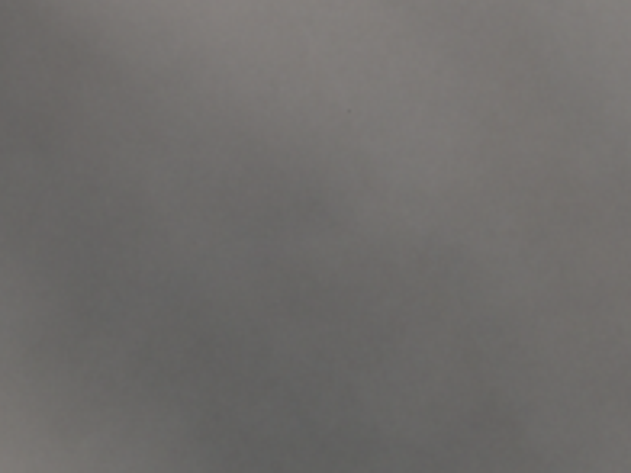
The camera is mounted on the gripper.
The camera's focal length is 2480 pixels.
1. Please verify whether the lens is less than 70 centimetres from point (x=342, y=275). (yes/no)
yes
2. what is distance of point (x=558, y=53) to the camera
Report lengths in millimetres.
496 millimetres
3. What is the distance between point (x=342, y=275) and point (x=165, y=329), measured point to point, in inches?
1.4 inches
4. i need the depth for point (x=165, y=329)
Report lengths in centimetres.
45.4 centimetres
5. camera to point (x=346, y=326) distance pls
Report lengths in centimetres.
45.9 centimetres
